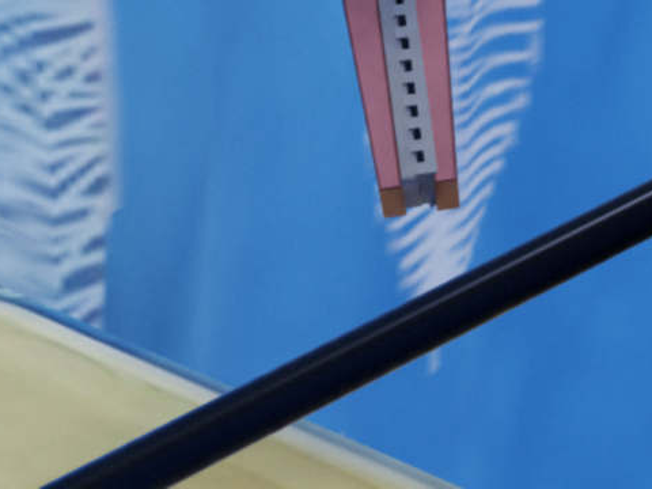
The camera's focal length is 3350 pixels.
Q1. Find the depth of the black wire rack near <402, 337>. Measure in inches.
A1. 10.3 in

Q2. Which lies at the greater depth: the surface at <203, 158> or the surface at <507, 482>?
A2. The surface at <507, 482>

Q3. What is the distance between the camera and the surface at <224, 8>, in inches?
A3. 40.6 in

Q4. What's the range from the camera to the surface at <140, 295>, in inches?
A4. 40.1 in

